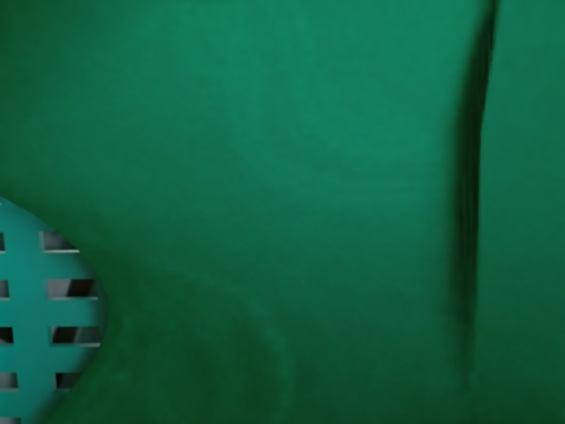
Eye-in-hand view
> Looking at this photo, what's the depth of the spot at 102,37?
about 6.5 centimeters
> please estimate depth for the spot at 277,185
about 7.3 centimeters
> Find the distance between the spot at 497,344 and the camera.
about 7.5 centimeters
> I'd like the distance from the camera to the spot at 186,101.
about 6.8 centimeters
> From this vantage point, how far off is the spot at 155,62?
about 6.6 centimeters
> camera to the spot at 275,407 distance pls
about 9.5 centimeters
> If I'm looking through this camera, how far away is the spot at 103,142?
about 7.6 centimeters
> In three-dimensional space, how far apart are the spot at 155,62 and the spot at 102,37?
about 0.5 centimeters
